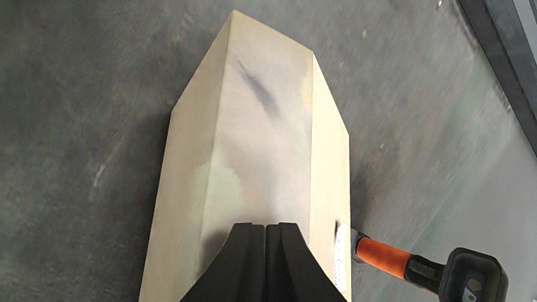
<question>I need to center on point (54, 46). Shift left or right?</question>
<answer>Left</answer>
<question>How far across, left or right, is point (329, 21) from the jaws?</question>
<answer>Right 8.8 centimetres</answer>
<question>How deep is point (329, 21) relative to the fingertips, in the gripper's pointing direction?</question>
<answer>About 31.7 centimetres</answer>
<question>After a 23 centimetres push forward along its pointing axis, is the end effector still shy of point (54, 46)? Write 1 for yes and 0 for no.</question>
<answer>0</answer>
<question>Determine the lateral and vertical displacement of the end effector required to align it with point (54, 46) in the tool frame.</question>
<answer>Left 16.9 centimetres / up 7.7 centimetres</answer>
